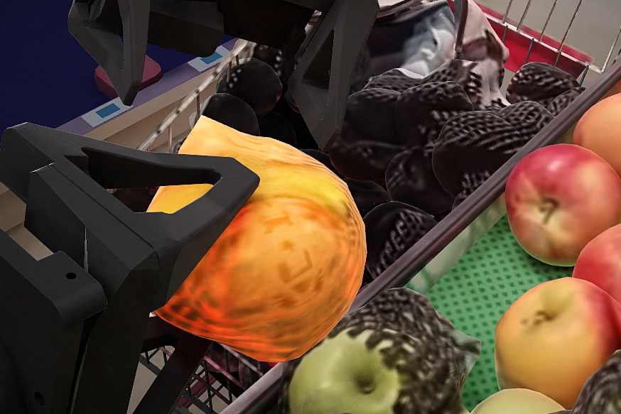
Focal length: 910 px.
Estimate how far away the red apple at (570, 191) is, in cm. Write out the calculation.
Real span ≈ 7.5 cm
Edge pixels: (516, 239), (605, 161)
Span in pixels = √((605 - 516)² + (239 - 161)²) = 118 px
Depth = focal length · real span / span in pixels = 910 · 7.5 / 118 = 57.8 cm
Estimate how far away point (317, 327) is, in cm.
31.3
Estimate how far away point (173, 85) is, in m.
1.809
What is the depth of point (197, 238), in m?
0.247
